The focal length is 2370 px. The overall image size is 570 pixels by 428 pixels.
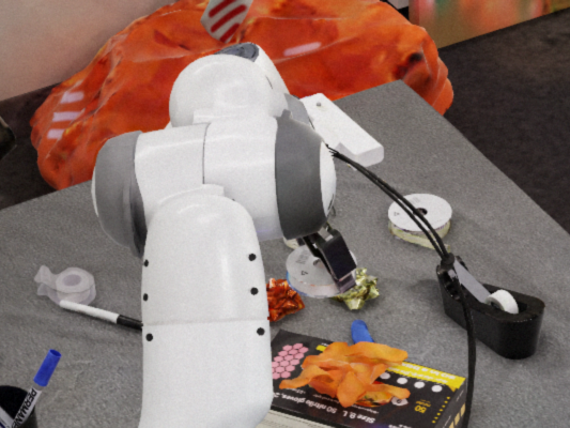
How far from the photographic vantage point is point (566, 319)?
290.9cm

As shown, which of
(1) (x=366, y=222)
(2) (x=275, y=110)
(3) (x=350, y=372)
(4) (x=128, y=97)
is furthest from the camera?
(4) (x=128, y=97)

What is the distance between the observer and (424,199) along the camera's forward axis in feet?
10.133

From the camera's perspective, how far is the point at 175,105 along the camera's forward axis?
2.172m

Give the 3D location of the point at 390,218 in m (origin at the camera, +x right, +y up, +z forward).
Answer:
(0.137, -0.006, 3.059)

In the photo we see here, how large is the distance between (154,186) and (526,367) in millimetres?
879

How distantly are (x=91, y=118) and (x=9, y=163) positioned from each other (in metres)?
0.476

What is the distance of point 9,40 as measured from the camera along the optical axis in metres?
4.470

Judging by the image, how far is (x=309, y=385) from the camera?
274.2 cm

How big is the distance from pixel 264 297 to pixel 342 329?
89.4cm

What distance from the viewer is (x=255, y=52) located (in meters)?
2.524

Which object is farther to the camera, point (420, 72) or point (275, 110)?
point (420, 72)

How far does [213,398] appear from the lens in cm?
198.6

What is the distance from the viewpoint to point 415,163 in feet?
10.486

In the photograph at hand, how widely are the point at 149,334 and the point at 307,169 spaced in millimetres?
202

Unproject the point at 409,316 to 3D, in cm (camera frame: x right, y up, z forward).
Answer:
(15.3, -12.6, 292.9)

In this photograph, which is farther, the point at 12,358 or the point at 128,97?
the point at 128,97
